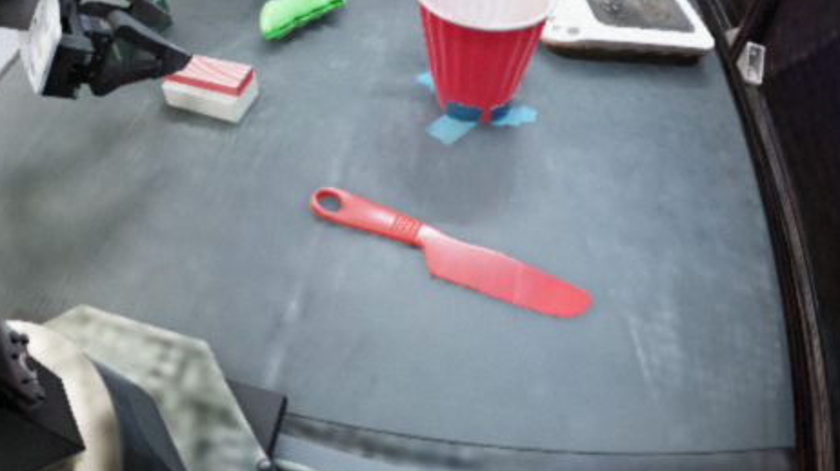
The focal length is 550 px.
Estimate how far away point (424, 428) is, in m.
0.281
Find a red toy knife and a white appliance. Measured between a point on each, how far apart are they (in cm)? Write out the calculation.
Red toy knife: at (524, 284), depth ≈ 32.9 cm
White appliance: at (600, 11), depth ≈ 45.6 cm
Gap across the image ≈ 25.5 cm
Depth gap = 45.6 - 32.9 = 12.7 cm
Straight-line distance = sqrt(gap across the image^2 + depth gap^2) = sqrt(25.5^2 + 12.7^2) = 28.5 cm
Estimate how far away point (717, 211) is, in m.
0.357
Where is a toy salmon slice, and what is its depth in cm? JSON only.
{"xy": [240, 77], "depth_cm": 41.2}
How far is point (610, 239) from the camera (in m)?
0.349
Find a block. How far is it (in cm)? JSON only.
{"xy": [210, 100], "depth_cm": 41.7}
